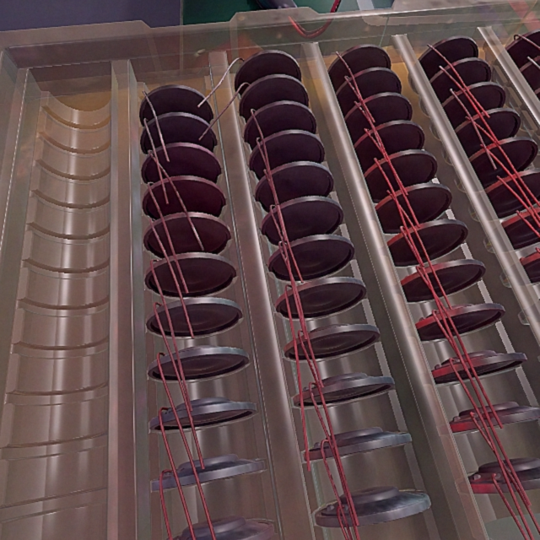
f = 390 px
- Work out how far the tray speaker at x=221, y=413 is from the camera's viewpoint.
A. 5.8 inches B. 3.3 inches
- A
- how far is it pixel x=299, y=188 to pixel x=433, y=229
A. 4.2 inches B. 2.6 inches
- B
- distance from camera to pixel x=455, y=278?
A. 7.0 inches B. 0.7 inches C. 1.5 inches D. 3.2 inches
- A
